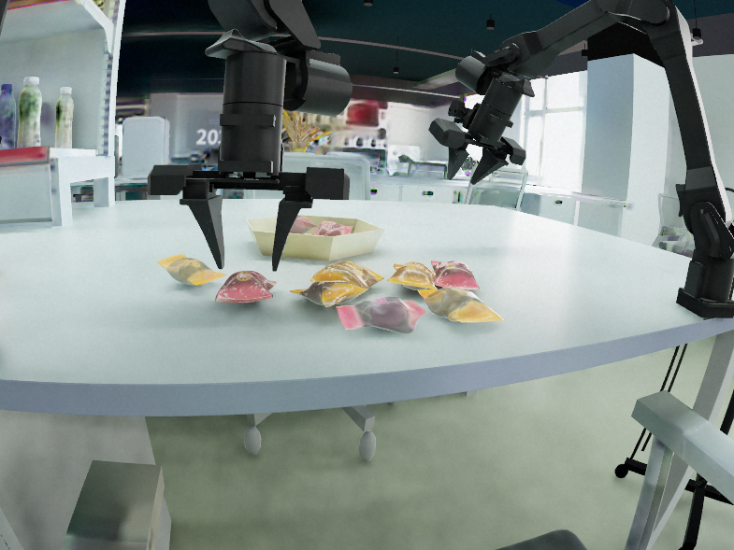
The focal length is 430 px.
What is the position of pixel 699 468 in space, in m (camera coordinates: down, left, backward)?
(0.207, -0.351, -0.330)

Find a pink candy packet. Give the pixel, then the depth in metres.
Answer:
(239, 285), 0.391 metres

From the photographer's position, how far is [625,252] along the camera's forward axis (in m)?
0.813

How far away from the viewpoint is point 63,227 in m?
0.760

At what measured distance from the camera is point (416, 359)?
31.2cm

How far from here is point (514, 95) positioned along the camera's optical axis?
0.633 m

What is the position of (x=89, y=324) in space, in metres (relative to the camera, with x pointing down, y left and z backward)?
(0.044, 0.240, -0.319)

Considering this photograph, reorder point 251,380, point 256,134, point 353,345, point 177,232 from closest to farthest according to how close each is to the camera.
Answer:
point 251,380 → point 353,345 → point 256,134 → point 177,232

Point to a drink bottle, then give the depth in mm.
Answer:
(64,136), 915 mm

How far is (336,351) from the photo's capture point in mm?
317

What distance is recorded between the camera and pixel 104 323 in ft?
1.068

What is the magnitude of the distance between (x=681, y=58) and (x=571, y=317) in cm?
36.3

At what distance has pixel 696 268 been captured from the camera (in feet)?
1.371

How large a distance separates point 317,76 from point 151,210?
0.835 metres

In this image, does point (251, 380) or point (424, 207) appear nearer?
point (251, 380)

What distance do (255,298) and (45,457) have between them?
307mm

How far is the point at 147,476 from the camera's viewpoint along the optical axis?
11.00 inches

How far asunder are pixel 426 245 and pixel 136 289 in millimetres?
483

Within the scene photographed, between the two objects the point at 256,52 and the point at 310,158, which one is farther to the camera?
the point at 310,158
